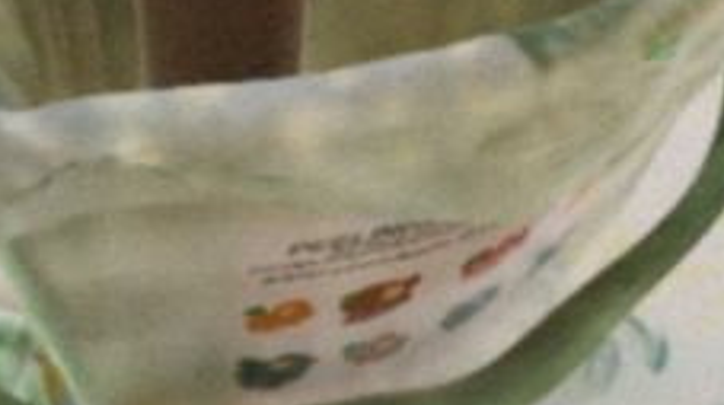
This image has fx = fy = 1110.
Operator: How far away from the viewer does the point at column 269, row 263 sit (centimetres)?
Robot: 27.7
Operator: How far away from the viewer does the point at column 464, row 263 sit (centimetres)?
Robot: 31.4
Operator: How far away from the viewer does the point at column 575, row 231 sit (centimetres)?
Robot: 36.6
Operator: How far away from the viewer does the point at column 339, row 368 sit (centimetres)?
Robot: 33.8
